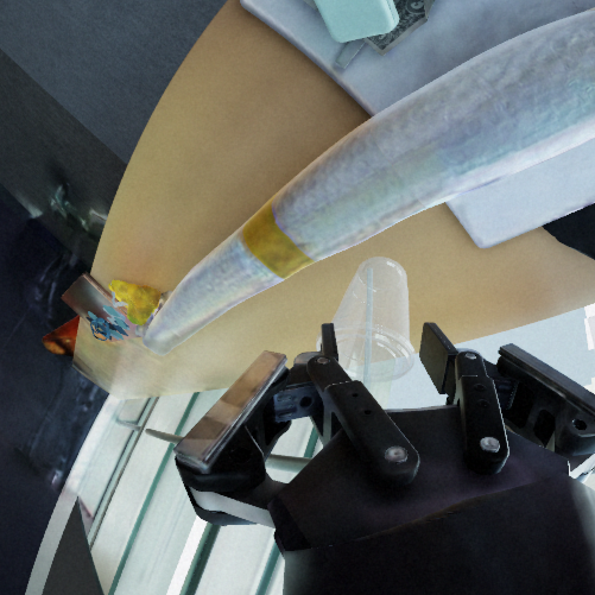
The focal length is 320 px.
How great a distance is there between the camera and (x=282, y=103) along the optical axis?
23.8 cm

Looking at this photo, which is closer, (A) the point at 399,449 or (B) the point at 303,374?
(A) the point at 399,449

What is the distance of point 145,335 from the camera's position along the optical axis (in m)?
0.600

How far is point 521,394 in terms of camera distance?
104 mm

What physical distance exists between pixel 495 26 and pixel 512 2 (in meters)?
0.022

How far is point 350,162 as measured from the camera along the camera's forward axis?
18.7 cm

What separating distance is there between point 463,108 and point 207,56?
0.712 feet

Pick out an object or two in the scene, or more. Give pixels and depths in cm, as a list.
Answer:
- clear plastic cup (364,299): 28.5 cm
- yellow crumpled wrapper (134,297): 56.4 cm
- small mint-green block (347,2): 12.8 cm
- long wrapped roll (444,154): 15.6 cm

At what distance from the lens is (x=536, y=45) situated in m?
0.093

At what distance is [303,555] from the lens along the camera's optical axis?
0.154 ft

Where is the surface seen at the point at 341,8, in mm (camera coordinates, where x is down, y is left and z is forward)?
(-170, -23, 133)

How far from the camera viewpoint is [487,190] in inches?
8.67

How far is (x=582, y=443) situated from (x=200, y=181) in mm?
376

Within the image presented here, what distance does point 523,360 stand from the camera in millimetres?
100

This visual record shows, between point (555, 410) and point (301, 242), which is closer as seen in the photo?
point (555, 410)

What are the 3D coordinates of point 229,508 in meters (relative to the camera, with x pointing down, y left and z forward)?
(0.056, 0.019, 0.072)

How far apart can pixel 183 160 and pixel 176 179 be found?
3.2 cm

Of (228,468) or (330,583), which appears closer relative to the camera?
(330,583)
